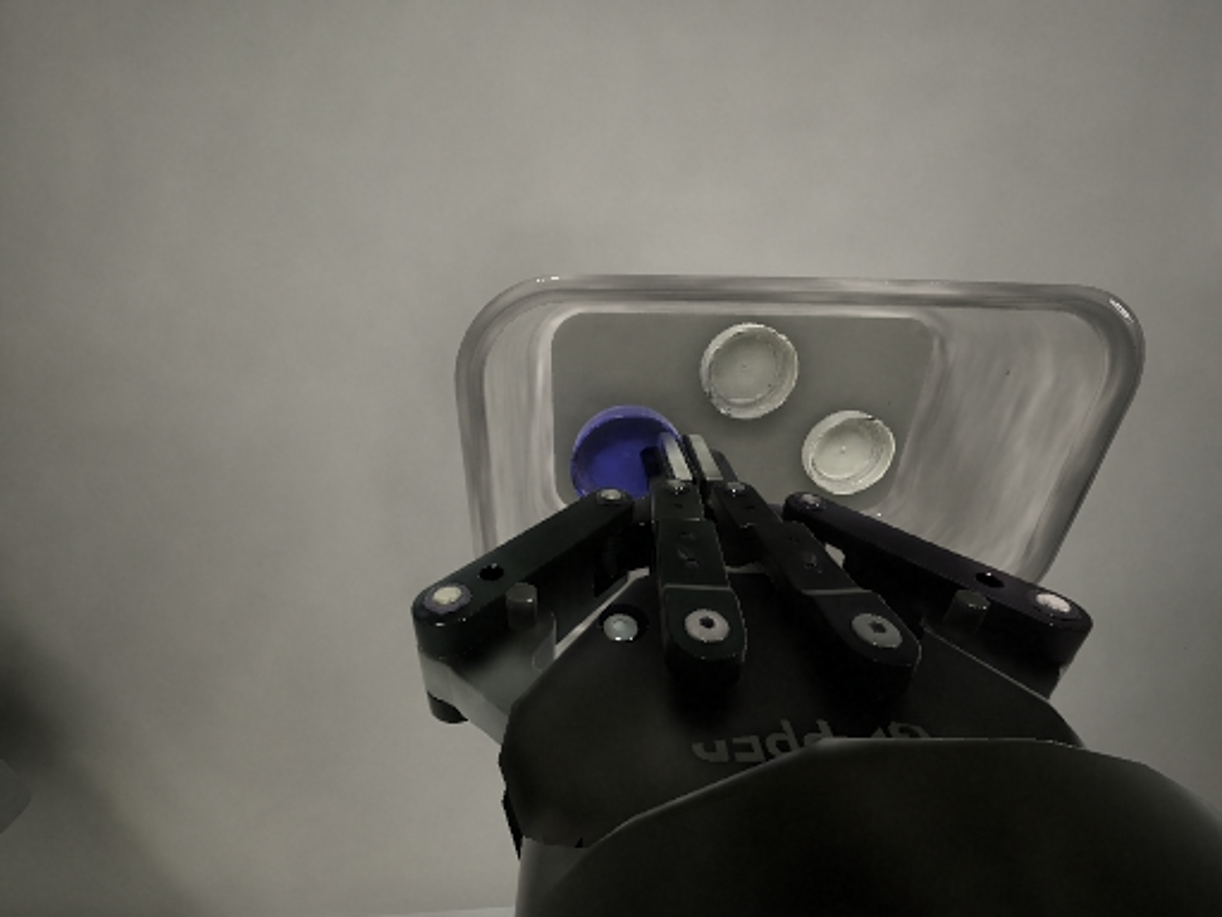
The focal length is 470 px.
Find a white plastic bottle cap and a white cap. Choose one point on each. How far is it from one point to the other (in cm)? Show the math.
White plastic bottle cap: pixel (748, 378), depth ≈ 17.1 cm
White cap: pixel (855, 466), depth ≈ 18.8 cm
Difference in the image plane ≈ 5.7 cm
Depth difference = 18.8 − 17.1 = 1.7 cm
Straight-line distance = √(difference in the image plane² + depth difference²) = √(5.7² + 1.7²) = 5.9 cm
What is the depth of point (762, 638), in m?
0.08
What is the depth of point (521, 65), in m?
0.14
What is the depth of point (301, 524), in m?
0.19
